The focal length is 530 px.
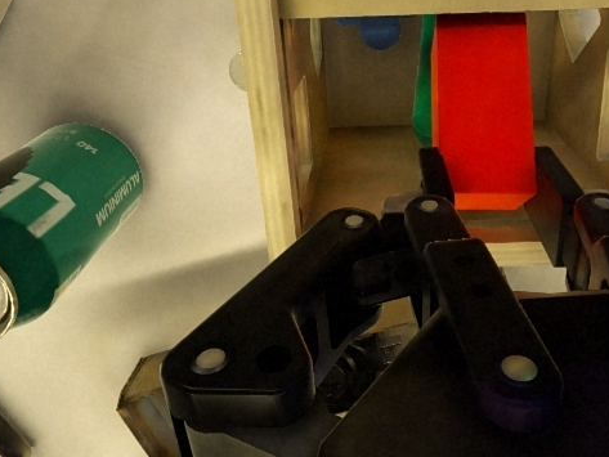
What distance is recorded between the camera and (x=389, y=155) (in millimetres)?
249

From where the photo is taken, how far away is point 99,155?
298 millimetres

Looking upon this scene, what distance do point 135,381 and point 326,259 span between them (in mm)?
311

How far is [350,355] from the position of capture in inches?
13.12

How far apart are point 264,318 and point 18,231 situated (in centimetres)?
17.7

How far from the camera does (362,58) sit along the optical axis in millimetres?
271

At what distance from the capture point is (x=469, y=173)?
5.97 inches

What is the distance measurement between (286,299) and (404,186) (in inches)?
5.14

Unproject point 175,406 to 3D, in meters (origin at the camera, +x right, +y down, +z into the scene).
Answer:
(-0.018, 0.026, 0.089)

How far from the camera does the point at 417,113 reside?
0.645ft

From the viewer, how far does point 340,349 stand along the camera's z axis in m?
0.122

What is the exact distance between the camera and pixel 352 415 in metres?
0.080

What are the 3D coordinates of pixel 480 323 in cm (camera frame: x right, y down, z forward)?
(2.8, 1.4, 8.1)

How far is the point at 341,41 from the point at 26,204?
16.2 centimetres
